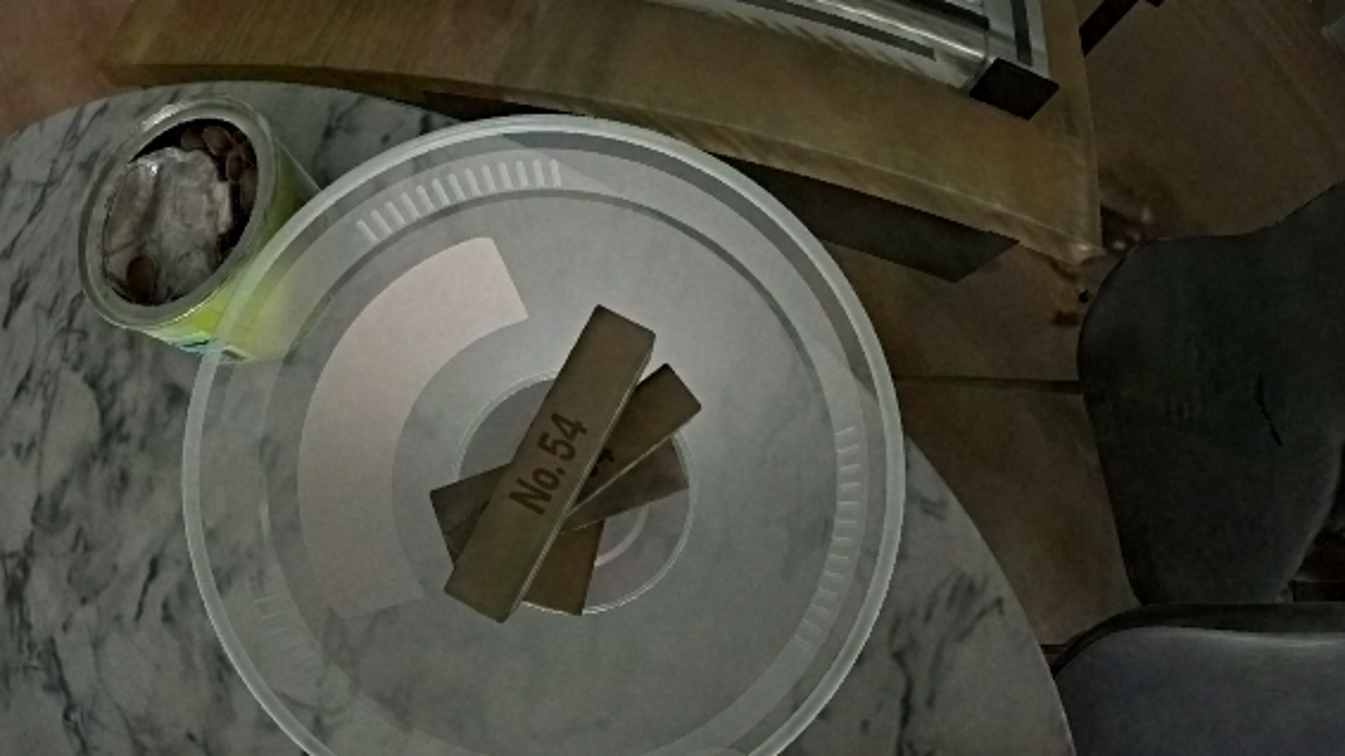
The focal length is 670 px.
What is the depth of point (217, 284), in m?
0.177
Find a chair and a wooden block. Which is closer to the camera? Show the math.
Chair: pixel (1215, 410), depth ≈ 53.6 cm
Wooden block: pixel (557, 438), depth ≈ 14.7 cm
Compare the depths: 14.7 < 53.6
Closer: wooden block
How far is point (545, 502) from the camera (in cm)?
14.5
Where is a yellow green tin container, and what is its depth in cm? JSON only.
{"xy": [120, 224], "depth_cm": 19.1}
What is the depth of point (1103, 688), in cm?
47.4
